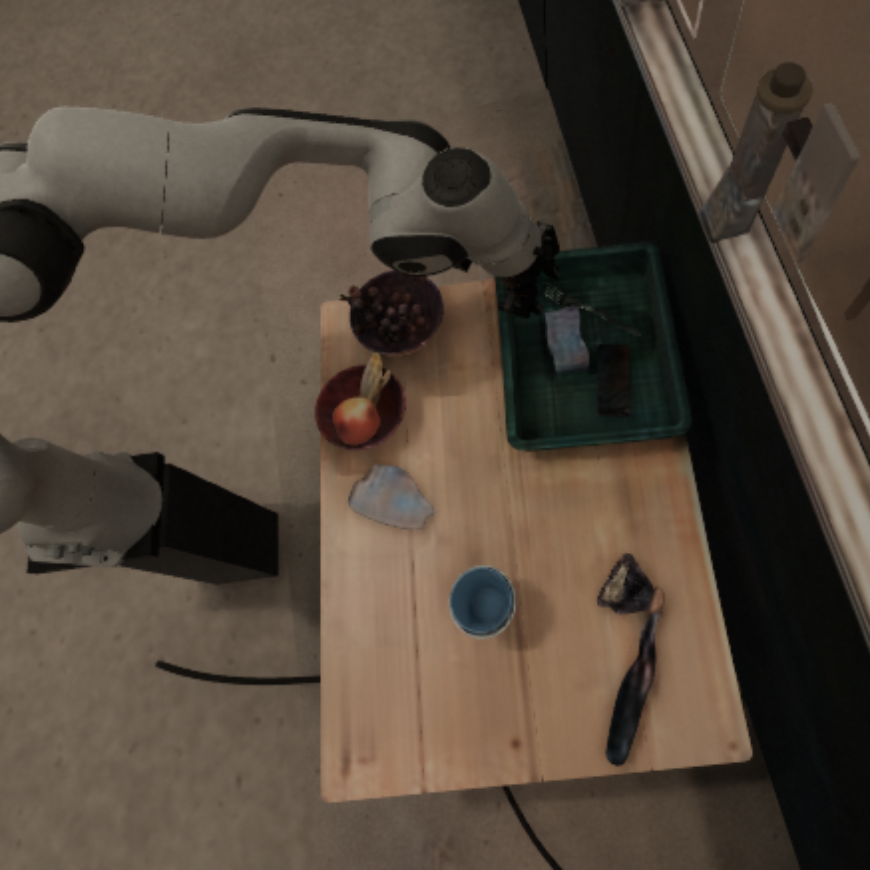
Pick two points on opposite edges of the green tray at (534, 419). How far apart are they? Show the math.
Actual span: about 27.4 cm
Opposite edges: (501, 356), (676, 338)
Span in the image = sqrt((676 - 501)^2 + (356 - 338)^2) = 176 px
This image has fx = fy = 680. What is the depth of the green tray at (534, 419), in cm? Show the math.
Distance from the camera = focal length * actual span / span in the image = 680 * 27.4 / 176 = 105.9 cm
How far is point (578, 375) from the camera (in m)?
1.13
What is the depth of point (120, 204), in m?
0.63
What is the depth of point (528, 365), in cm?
114.6
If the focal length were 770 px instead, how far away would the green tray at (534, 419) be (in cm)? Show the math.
Distance from the camera = focal length * actual span / span in the image = 770 * 27.4 / 176 = 119.9 cm
